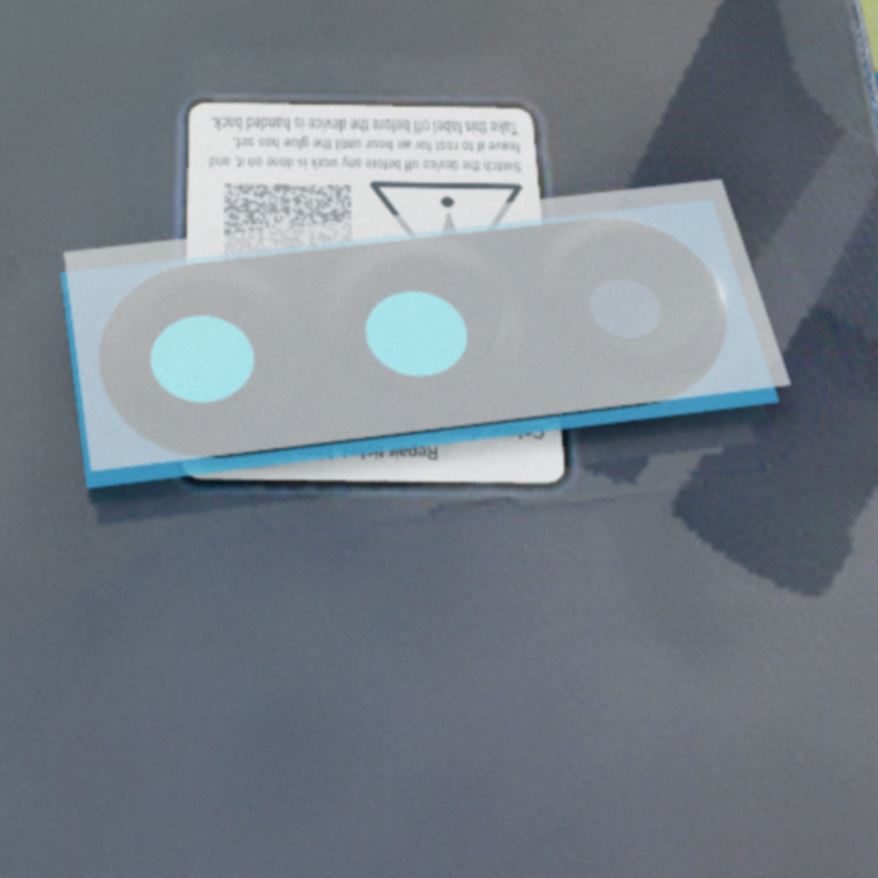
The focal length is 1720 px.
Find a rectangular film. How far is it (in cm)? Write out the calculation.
Pixel: (307, 333)
Edges: (76, 361), (754, 278)
Span in the image = √((754 - 76)² + (361 - 278)²) = 683 px
Physical span ≈ 4.5 cm
Depth = focal length · physical span / span in the image = 1720 · 4.5 / 683 = 11.3 cm
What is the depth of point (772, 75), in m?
0.126
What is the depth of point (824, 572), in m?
0.108
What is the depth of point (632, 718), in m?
0.103
